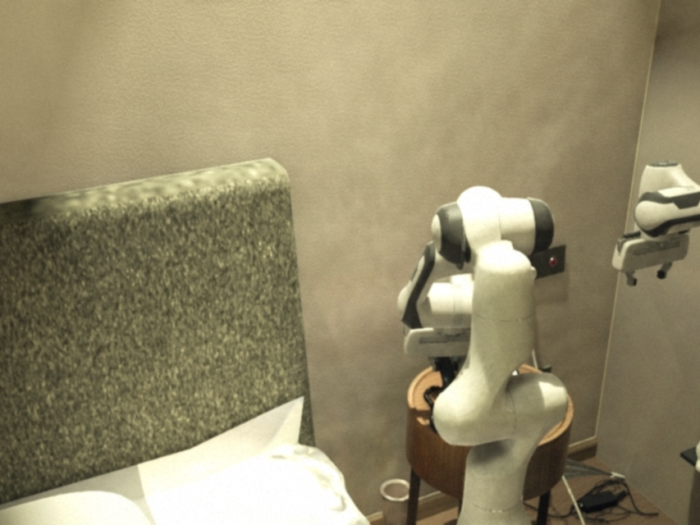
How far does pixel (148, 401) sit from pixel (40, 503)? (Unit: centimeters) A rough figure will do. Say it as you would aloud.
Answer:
thirty-one centimetres
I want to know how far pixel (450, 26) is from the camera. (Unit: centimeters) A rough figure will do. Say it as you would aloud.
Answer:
two hundred twenty-five centimetres
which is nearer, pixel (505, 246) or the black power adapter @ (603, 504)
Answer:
pixel (505, 246)
